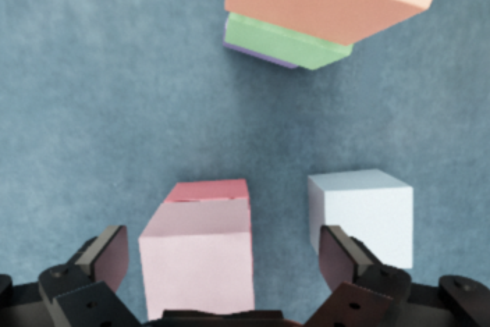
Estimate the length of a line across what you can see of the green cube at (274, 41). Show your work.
Actual size ≈ 6.9 cm
Opposite edges: (227, 29), (339, 58)
Size in pixels = √((339 − 227)² + (58 − 29)²) = 116 px
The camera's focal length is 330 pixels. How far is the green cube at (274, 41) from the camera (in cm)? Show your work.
Distance from the camera = focal length × actual size / size in pixels = 330 × 6.9 / 116 = 19.6 cm
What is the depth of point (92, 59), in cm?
31.9
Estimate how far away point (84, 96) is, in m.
0.326
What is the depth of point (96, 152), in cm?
33.5
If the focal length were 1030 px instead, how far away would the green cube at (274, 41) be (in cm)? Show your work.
Distance from the camera = focal length × actual size / size in pixels = 1030 × 6.9 / 116 = 61.3 cm
